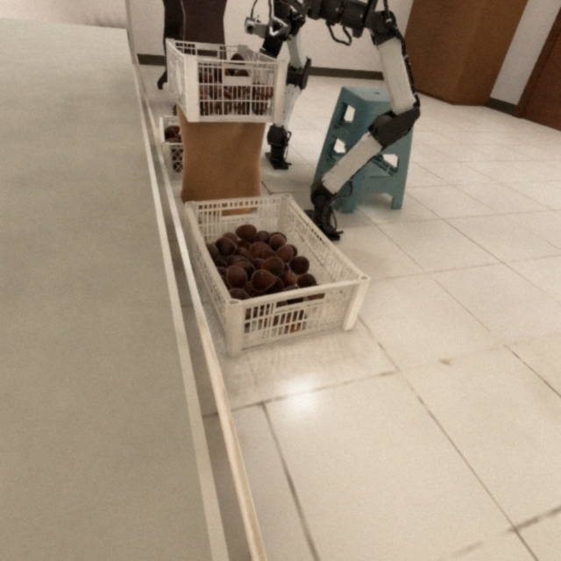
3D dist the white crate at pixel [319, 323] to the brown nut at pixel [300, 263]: 20.9 centimeters
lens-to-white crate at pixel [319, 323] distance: 81.5 centimeters
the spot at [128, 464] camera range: 56.4 centimeters
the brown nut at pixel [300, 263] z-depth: 96.5 centimeters
